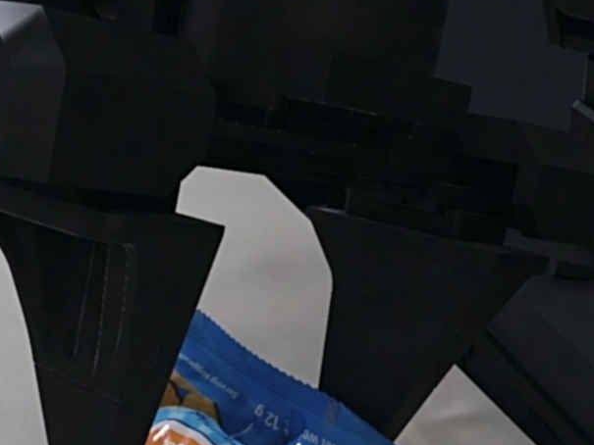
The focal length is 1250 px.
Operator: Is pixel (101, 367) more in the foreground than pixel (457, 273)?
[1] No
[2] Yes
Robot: 2
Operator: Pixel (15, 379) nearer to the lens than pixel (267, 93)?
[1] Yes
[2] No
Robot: 2
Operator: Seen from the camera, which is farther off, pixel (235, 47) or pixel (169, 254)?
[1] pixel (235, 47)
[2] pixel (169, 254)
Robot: 1
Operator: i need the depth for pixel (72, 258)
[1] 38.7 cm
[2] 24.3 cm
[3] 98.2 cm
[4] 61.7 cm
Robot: 2
